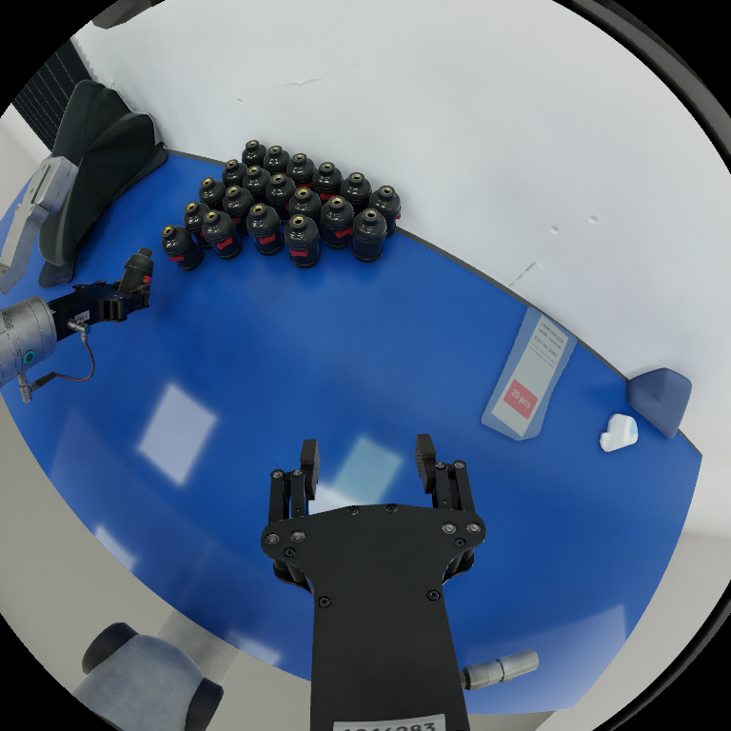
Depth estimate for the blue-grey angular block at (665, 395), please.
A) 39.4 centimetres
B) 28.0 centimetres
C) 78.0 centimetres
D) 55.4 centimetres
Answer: B
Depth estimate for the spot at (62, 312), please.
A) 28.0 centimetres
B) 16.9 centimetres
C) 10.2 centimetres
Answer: B
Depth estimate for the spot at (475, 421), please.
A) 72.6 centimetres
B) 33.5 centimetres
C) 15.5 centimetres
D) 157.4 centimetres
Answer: B
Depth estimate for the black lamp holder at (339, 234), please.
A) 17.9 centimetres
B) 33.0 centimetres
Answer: B
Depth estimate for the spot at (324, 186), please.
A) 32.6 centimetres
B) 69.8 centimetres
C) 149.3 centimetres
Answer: A
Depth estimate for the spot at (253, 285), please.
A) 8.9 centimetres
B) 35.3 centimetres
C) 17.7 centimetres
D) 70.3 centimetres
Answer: B
